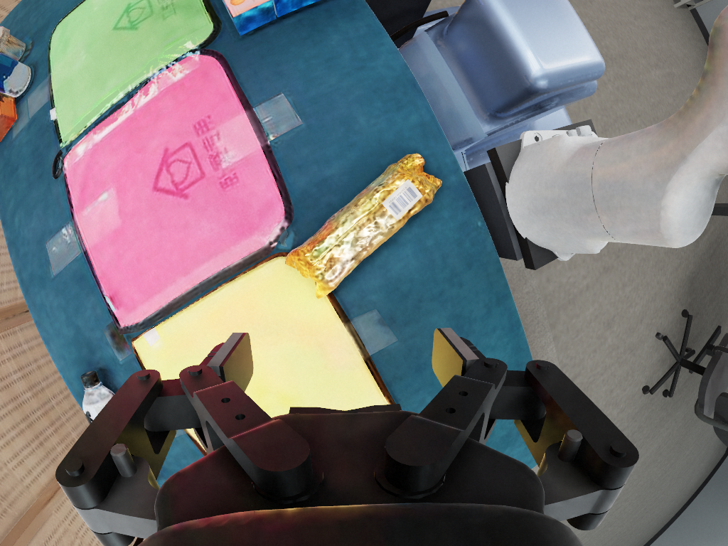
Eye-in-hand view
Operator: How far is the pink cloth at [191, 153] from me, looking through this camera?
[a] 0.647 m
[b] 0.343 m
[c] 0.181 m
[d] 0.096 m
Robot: b
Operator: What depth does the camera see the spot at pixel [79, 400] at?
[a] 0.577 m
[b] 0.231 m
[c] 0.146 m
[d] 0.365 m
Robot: d
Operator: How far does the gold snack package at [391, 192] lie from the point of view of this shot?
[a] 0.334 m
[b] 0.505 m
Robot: a
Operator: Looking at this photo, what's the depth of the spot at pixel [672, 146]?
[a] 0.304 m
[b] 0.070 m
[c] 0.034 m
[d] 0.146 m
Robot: d
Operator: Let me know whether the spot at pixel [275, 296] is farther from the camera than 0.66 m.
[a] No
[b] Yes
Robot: a
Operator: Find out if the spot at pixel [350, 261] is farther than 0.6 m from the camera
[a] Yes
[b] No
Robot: b
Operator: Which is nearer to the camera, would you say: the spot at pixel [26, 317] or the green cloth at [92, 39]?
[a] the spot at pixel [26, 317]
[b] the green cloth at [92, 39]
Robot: b
